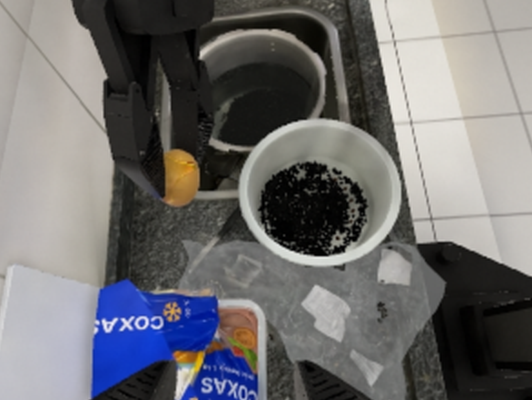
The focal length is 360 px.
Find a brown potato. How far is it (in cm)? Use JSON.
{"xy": [182, 170], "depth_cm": 29.3}
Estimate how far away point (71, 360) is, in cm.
46.5
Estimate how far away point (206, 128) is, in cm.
32.2
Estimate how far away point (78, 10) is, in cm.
22.3
